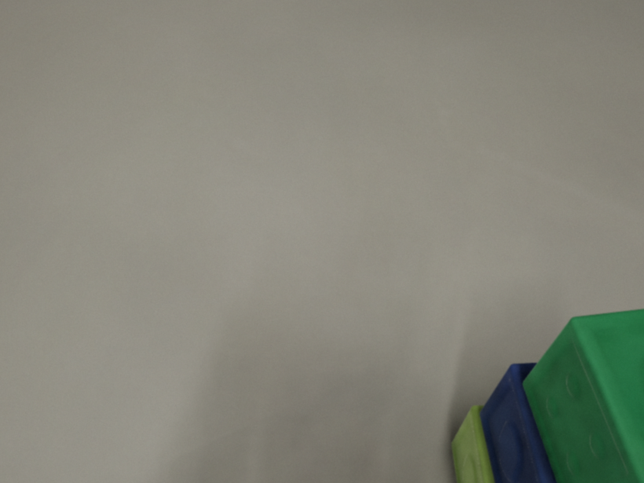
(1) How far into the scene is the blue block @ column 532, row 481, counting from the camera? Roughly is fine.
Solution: 0.23 meters.
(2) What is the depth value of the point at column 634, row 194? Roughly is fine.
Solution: 0.44 meters.
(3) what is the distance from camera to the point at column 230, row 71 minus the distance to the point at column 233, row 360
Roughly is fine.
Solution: 0.16 meters.
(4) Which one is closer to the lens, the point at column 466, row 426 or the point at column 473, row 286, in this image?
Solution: The point at column 466, row 426.
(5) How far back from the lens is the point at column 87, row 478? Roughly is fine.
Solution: 0.31 meters.
